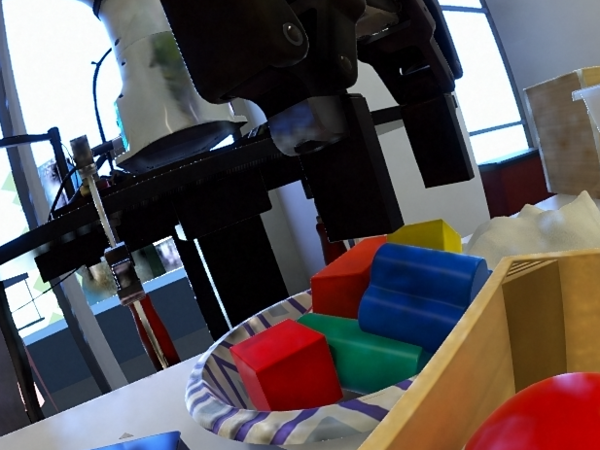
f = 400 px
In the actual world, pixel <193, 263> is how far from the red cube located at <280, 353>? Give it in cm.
109.0 centimeters
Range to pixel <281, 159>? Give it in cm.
45.2 centimeters
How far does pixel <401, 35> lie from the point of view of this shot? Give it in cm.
14.2 centimeters
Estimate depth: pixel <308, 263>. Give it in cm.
188.4 centimeters
